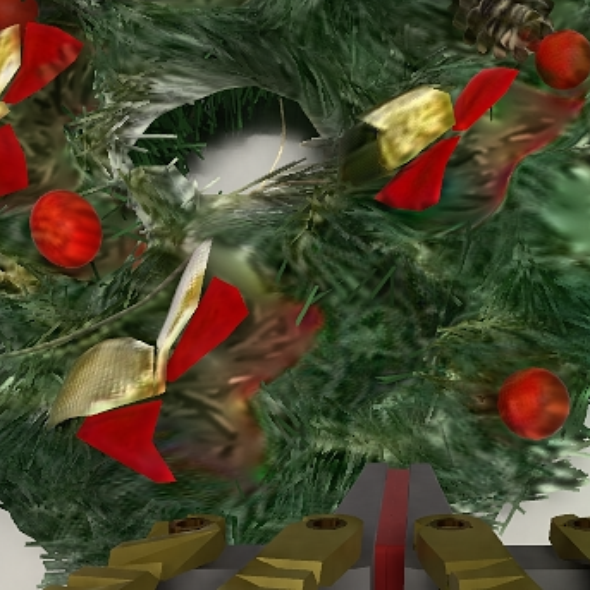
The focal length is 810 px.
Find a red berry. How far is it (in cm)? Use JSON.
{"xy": [570, 54], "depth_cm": 31.1}
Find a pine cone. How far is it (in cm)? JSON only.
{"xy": [492, 14], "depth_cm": 31.5}
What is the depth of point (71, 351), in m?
0.265
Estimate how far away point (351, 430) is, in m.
0.254
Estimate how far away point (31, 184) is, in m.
0.293
